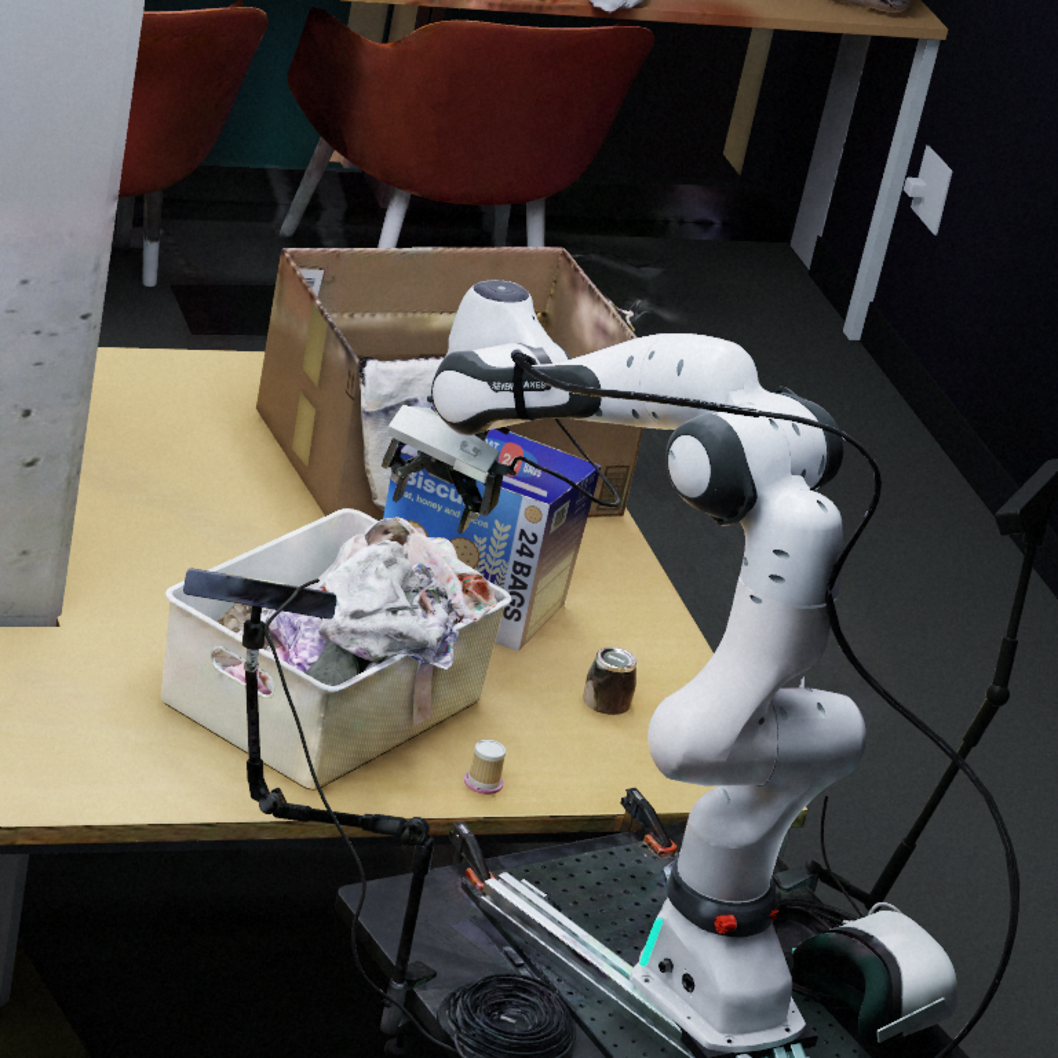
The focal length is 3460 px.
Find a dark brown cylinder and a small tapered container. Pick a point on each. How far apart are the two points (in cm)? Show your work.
Dark brown cylinder: at (606, 688), depth: about 463.7 cm
Small tapered container: at (484, 759), depth: about 441.3 cm
Offset across the image: about 18.1 cm
Depth offset = 463.7 - 441.3 = 22.4 cm
Straight-line distance = sqrt(offset across the image^2 + depth offset^2) = sqrt(18.1^2 + 22.4^2) = 28.8 cm
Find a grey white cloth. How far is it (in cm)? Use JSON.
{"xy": [364, 631], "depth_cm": 435.6}
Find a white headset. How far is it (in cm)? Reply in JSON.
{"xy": [890, 1002], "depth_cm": 405.2}
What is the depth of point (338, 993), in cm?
525.6
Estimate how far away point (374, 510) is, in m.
4.975
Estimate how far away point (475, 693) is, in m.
4.604
